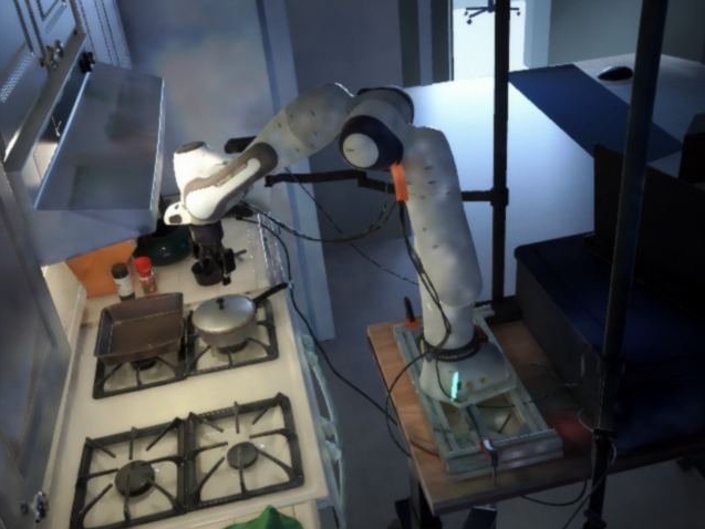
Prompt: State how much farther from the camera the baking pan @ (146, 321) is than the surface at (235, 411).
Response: 0.33m

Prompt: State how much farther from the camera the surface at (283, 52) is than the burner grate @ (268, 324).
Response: 0.59m

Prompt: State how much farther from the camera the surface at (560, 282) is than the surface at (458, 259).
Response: 0.31m

